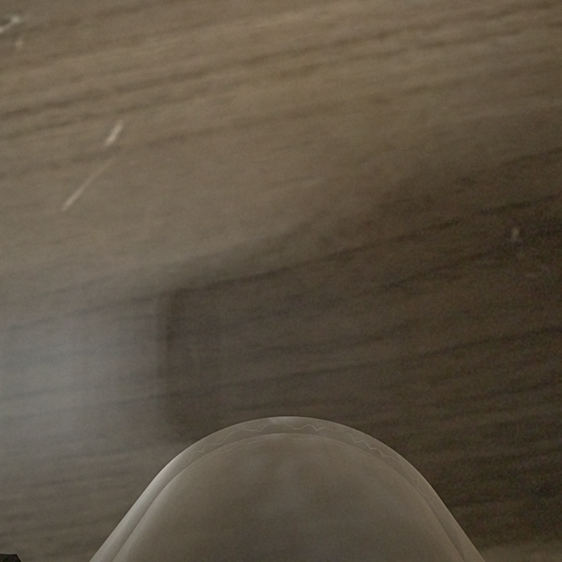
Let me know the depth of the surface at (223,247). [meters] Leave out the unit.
0.132
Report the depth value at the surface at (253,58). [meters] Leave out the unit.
0.131
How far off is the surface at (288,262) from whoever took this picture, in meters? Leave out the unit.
0.131
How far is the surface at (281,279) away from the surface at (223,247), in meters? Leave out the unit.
0.015
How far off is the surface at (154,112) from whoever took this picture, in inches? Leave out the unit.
5.2
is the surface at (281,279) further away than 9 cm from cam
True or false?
true
